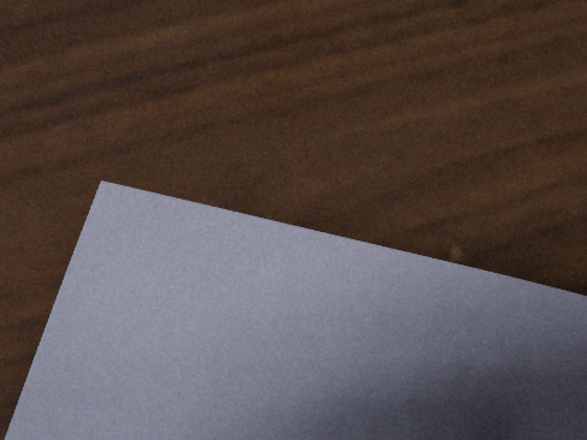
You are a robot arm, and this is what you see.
(1) Pixel (338, 28) or pixel (219, 427): which one is nearer the camera?
Solution: Pixel (219, 427).
(2) Guess how far pixel (404, 238) is from the lens.
Solution: 7.3 in.
(3) What's the camera depth reading for pixel (533, 132)?
Solution: 7.5 in.
(4) I'd like the distance from the camera to pixel (488, 95).
Solution: 7.6 in.
